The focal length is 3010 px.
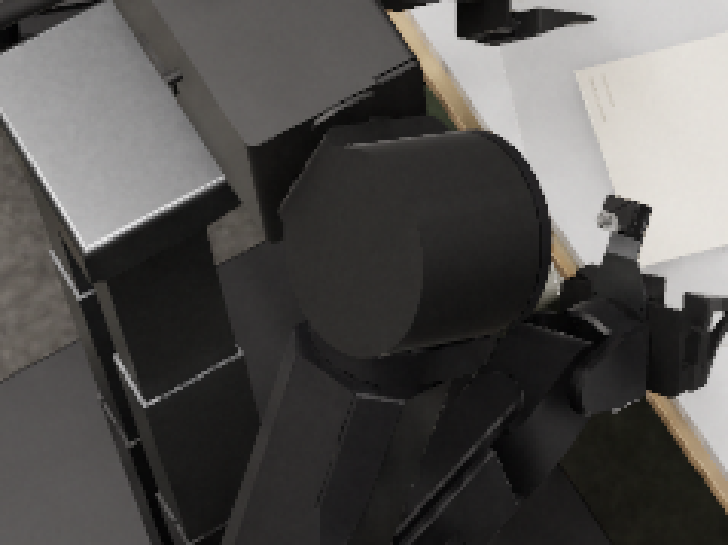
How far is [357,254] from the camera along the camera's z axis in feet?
5.568

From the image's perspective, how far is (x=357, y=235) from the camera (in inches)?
66.73

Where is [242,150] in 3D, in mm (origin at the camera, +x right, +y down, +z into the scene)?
(-69, -69, 1717)

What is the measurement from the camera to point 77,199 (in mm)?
1822

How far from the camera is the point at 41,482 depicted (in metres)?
2.649

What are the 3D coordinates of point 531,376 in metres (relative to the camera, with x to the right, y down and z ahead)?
(0.111, 0.069, 2.000)

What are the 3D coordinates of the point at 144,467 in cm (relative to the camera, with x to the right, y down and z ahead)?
(-16.7, 14.9, 231.4)

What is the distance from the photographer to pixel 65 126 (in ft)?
6.056

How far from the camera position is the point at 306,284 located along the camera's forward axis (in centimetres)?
173.6

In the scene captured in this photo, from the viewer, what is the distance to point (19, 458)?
2.661 m

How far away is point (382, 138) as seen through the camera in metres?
1.726

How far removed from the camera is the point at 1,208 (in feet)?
10.058
